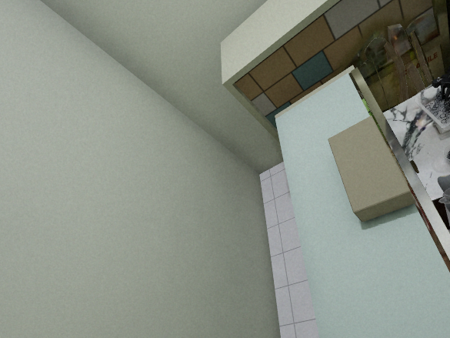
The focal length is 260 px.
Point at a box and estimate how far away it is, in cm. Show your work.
Location: (361, 176)
Edge pixels: (345, 129), (387, 213)
Apparent size = sqrt((387 - 345)^2 + (213 - 129)^2) = 94 px
Physical size: about 35.7 cm
Depth = focal length * physical size / apparent size = 260 * 35.7 / 94 = 98.7 cm
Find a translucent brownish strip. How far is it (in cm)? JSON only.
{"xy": [414, 72], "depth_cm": 140.0}
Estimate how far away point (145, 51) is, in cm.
176.2
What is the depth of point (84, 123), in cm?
139.5
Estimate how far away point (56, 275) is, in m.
1.02
